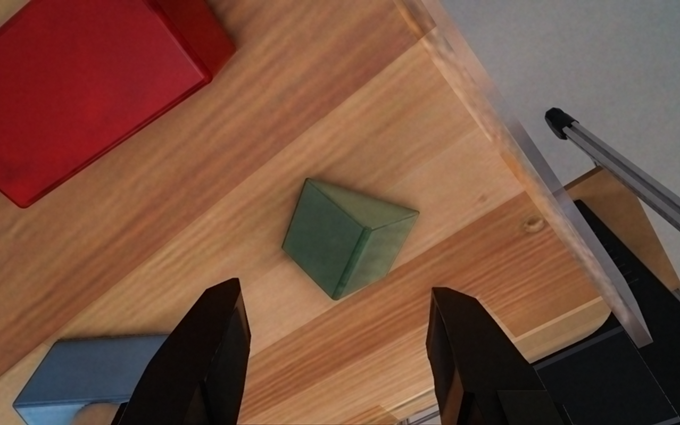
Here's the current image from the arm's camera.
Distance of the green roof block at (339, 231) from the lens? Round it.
About 13 centimeters

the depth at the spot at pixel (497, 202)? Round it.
About 14 centimeters

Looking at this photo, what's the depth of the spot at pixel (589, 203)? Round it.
About 58 centimeters

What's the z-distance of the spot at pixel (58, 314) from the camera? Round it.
About 16 centimeters

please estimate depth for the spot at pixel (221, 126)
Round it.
About 12 centimeters

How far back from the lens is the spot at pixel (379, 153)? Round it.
About 13 centimeters

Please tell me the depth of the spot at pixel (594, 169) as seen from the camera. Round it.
About 56 centimeters

